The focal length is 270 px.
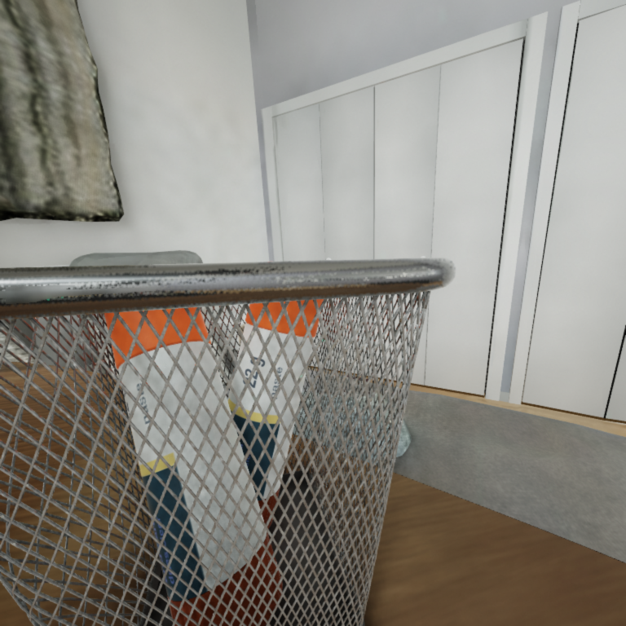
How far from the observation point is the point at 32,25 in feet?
3.322

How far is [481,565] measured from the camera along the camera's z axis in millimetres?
97

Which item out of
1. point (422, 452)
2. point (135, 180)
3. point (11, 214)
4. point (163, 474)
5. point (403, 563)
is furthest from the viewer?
point (135, 180)

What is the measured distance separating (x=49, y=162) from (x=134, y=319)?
1.534m

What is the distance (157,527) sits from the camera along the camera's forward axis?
73mm

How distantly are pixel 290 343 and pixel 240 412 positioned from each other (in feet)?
0.102

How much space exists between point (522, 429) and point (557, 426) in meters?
0.121

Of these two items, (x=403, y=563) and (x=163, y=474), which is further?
(x=403, y=563)

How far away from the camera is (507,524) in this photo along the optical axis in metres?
0.111

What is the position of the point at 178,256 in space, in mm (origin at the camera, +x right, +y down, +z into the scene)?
(-684, -287, 1375)

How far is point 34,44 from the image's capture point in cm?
102.2

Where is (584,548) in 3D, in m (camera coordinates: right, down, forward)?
(0.102, 0.088, 0.101)

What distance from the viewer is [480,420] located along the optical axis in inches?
32.71

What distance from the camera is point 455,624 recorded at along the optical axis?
82 mm

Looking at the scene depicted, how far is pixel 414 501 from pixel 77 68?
1.817 metres

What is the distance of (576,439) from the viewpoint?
0.757 meters

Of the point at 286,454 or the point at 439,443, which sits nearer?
the point at 286,454
